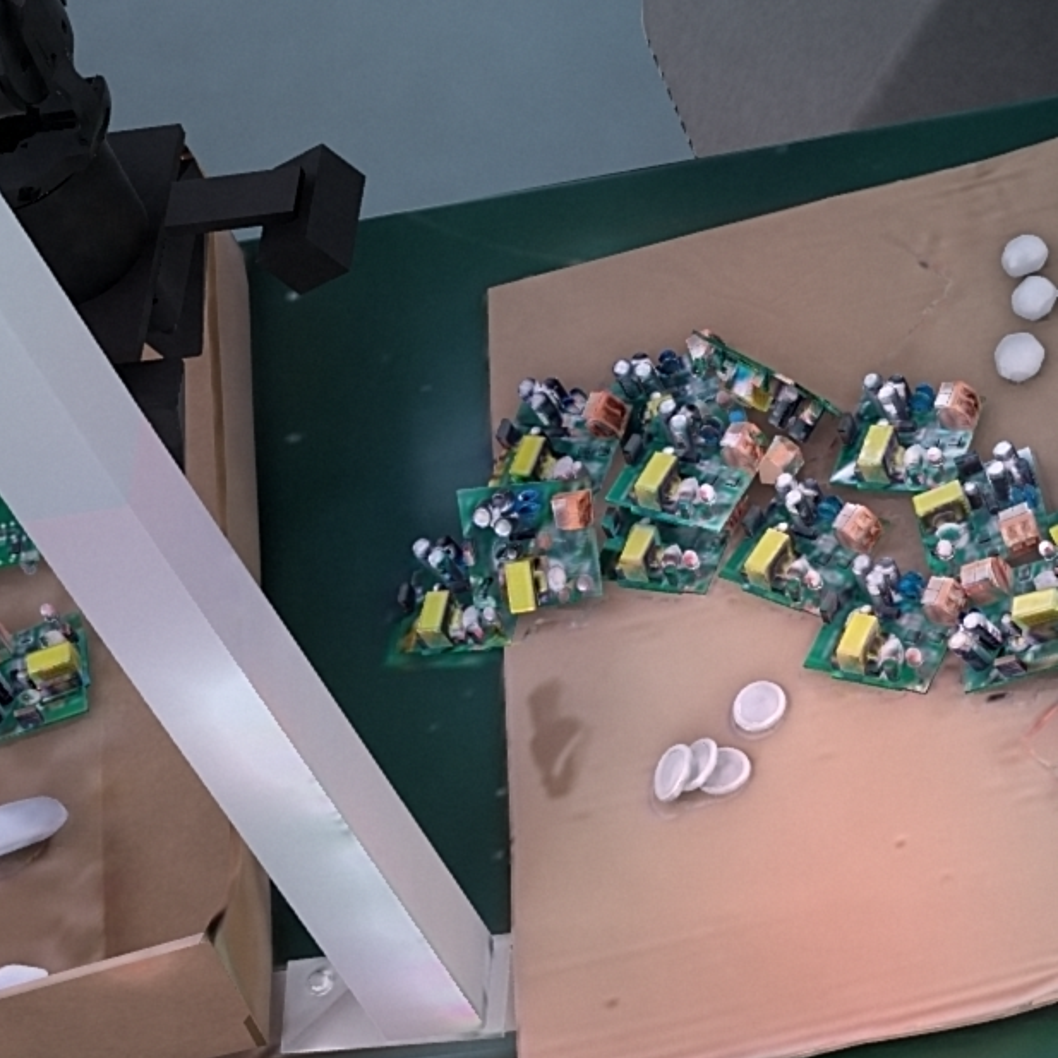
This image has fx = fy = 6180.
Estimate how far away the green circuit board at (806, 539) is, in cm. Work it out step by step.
True size ≈ 4.4 cm
Opposite edges: (773, 601), (830, 495)
Size in pixels = sqrt((830 - 773)^2 + (601 - 495)^2) = 120 px
Distance = focal length * true size / size in pixels = 6180 * 4.4 / 120 = 226.6 cm
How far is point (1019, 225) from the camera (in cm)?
227.1
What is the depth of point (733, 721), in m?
2.182
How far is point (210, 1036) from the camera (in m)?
2.173
